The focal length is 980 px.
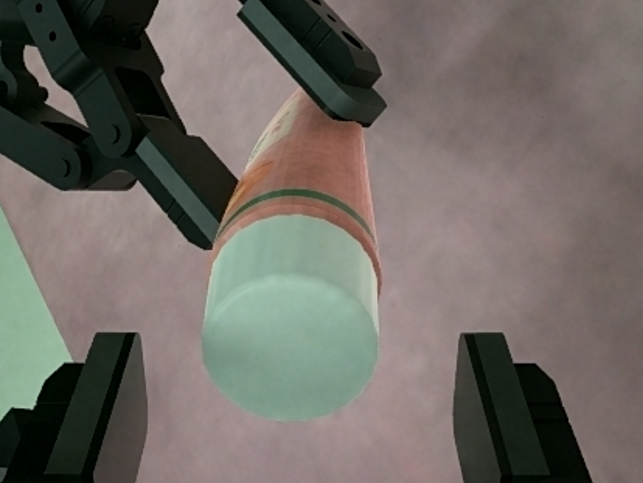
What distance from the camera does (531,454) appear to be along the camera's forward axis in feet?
0.443

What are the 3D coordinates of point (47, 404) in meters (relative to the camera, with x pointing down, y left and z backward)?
(0.025, 0.042, -0.151)

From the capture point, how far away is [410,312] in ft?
1.287

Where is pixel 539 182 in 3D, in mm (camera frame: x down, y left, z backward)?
(-22, -81, -366)

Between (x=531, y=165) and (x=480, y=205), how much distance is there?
0.026 metres

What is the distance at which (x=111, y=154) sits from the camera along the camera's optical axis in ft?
0.826

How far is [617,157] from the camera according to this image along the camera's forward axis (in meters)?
0.347

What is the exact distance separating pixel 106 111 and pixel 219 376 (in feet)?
0.342

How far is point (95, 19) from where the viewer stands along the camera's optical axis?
0.836 feet

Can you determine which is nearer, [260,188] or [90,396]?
[90,396]

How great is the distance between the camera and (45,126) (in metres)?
0.274

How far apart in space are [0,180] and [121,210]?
0.452 feet

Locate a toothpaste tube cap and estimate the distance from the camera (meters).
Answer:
[263, 316], 0.167 meters

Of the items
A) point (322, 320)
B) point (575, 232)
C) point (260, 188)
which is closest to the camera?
point (322, 320)

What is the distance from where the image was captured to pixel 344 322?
0.168 meters

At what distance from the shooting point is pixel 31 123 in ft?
0.871

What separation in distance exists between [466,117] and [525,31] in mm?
40

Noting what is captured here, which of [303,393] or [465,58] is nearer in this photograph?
[303,393]
